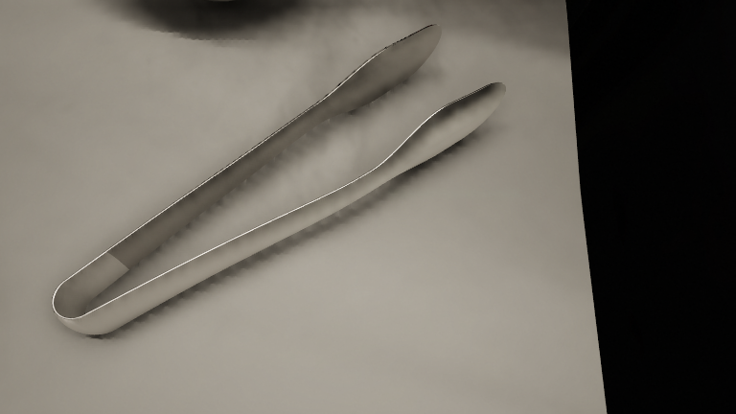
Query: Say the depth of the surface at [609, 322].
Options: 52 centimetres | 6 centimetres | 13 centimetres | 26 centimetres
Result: 26 centimetres
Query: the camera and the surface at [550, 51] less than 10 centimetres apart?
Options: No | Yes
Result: No
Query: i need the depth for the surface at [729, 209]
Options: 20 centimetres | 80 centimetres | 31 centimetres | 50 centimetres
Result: 20 centimetres
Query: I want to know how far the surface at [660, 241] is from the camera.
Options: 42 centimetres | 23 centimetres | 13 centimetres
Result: 23 centimetres
